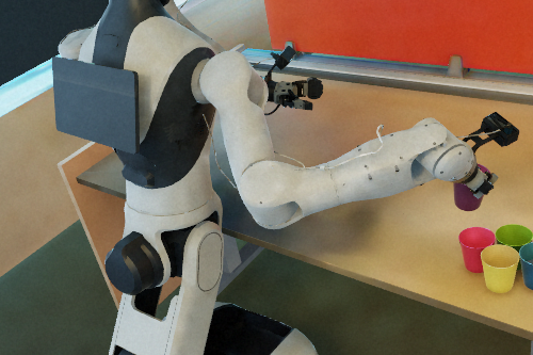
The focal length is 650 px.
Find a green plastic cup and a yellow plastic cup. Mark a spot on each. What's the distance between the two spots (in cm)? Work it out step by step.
Green plastic cup: pixel (522, 234), depth ≈ 147.4 cm
Yellow plastic cup: pixel (503, 256), depth ≈ 143.9 cm
Offset across the image ≈ 7.4 cm
Depth offset = 147.4 - 143.9 = 3.5 cm
Straight-line distance = √(offset across the image² + depth offset²) = √(7.4² + 3.5²) = 8.2 cm
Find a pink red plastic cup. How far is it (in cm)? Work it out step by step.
Pixel: (472, 256)
Edge pixels: (477, 227), (477, 272)
Span in pixels = 272 - 227 = 45 px
Real span ≈ 10.3 cm
Distance from the camera = focal length · real span / span in pixels = 650 · 10.3 / 45 = 148.8 cm
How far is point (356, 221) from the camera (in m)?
1.745
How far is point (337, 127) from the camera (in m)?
2.183
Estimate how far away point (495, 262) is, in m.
1.453
